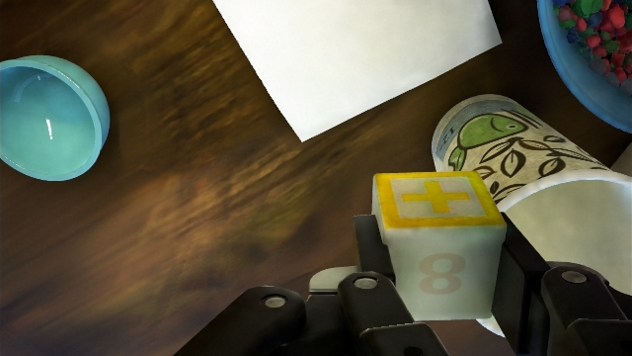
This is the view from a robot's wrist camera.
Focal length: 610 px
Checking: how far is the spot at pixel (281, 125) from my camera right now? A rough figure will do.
34 cm

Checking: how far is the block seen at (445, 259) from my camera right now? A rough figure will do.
15 cm

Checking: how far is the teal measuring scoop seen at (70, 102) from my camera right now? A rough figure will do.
32 cm

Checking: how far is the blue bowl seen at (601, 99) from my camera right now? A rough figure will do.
27 cm

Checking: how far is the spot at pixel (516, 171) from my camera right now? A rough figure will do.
25 cm

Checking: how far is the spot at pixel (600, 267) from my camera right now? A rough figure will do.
28 cm

